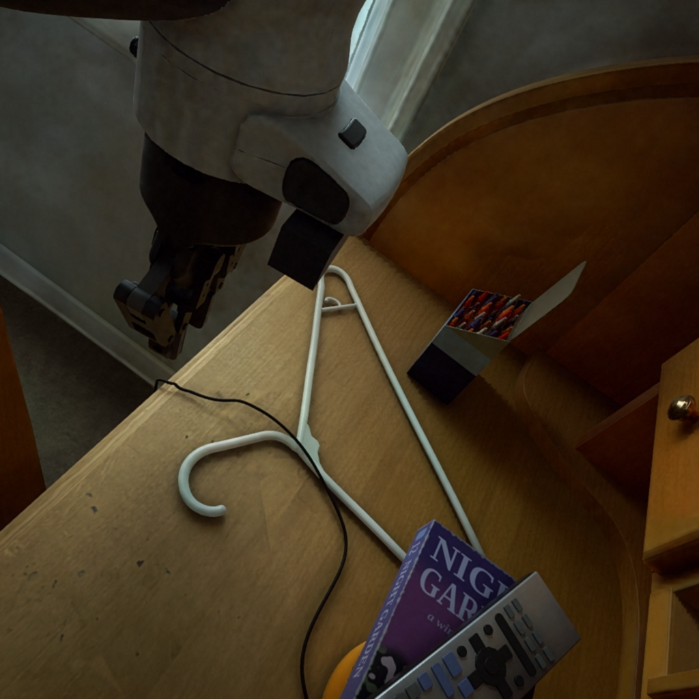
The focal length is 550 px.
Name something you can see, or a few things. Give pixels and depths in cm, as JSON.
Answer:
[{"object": "black cable", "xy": [255, 407], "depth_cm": 46.3}, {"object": "white coat hanger", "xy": [311, 449], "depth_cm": 47.0}, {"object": "crayon box", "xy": [479, 310], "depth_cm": 54.4}]

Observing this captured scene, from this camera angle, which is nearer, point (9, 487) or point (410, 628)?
point (410, 628)

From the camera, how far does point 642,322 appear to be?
0.576m

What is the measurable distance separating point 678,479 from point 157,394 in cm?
39.2

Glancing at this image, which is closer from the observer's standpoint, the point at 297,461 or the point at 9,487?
the point at 297,461

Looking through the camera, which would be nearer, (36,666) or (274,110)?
(274,110)

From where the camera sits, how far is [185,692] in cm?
34.4

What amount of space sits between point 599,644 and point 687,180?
411mm

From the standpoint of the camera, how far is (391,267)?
66.8cm

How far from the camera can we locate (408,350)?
0.596 meters

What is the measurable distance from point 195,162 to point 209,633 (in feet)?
0.993

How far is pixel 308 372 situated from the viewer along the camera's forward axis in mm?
517

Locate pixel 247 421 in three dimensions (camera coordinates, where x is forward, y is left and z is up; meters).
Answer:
(0.472, 0.088, -0.062)

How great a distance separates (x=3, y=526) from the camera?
57.0 centimetres

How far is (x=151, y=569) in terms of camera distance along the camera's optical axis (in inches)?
14.85

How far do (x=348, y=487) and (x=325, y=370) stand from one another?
0.396ft

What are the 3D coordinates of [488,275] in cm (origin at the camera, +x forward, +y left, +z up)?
(62.7, -15.9, 8.5)

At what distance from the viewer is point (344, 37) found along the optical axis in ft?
0.727
